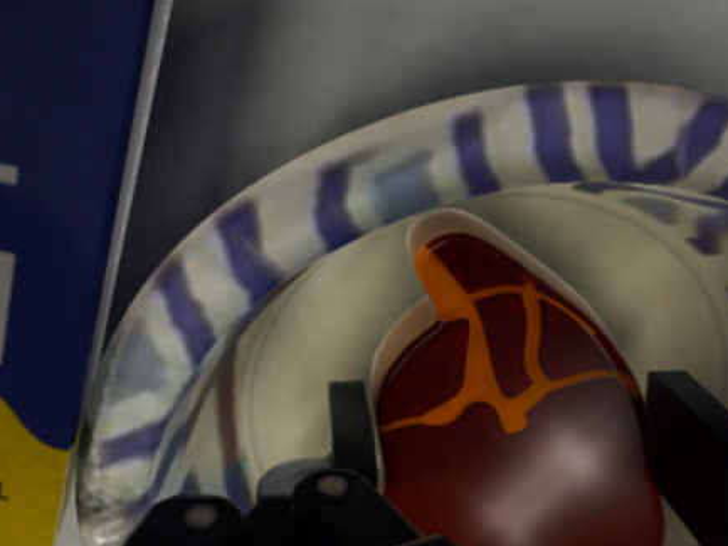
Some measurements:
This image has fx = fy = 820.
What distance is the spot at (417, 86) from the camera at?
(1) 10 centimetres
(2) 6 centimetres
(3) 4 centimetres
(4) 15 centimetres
4
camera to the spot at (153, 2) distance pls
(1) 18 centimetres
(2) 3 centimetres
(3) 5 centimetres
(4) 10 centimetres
4
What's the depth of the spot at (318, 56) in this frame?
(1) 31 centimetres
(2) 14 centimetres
2
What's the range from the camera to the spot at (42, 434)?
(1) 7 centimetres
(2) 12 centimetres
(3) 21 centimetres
2
